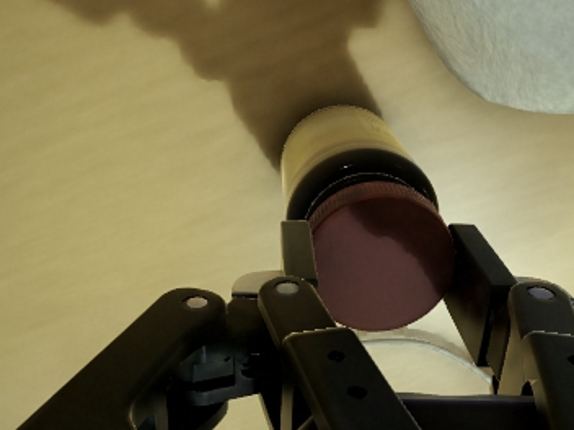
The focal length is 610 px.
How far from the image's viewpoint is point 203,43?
0.754 ft

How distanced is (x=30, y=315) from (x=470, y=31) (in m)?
0.217

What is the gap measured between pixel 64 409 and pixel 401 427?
0.161ft

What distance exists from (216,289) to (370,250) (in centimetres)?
12.5

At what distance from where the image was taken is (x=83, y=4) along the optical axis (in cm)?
22.3

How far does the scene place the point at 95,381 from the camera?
0.094 m

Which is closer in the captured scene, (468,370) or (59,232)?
(59,232)

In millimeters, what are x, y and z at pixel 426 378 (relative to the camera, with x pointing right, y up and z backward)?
(66, -78, -291)

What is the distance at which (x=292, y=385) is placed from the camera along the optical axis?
0.101 metres

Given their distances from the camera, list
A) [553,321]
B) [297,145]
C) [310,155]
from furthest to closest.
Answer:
[297,145]
[310,155]
[553,321]

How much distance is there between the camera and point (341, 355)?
9.7 cm

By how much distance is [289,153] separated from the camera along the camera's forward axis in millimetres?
222

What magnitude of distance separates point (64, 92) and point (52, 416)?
175 millimetres

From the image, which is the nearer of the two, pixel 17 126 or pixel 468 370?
pixel 17 126

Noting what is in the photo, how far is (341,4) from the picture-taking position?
227 millimetres

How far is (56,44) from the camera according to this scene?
0.228 meters

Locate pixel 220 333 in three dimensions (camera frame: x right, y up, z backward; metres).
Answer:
(-0.013, -0.023, -0.118)

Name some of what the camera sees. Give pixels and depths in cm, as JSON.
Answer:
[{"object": "dark red jar lid", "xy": [382, 282], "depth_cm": 16.3}]
